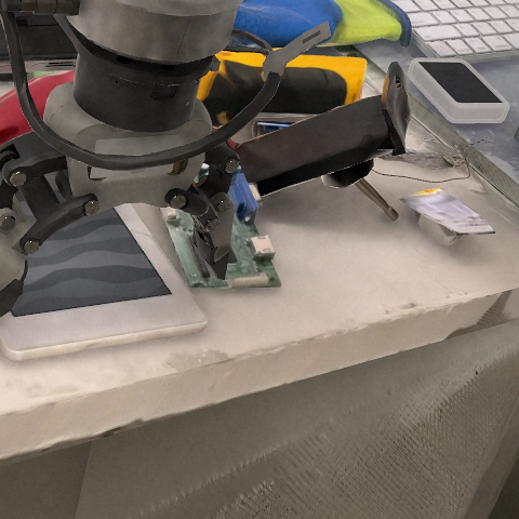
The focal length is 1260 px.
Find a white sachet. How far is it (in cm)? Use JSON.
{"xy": [433, 208], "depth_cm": 77.6}
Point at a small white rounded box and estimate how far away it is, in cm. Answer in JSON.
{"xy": [428, 85], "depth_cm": 90.6}
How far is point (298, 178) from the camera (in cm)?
73.9
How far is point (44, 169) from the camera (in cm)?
57.5
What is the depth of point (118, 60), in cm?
55.1
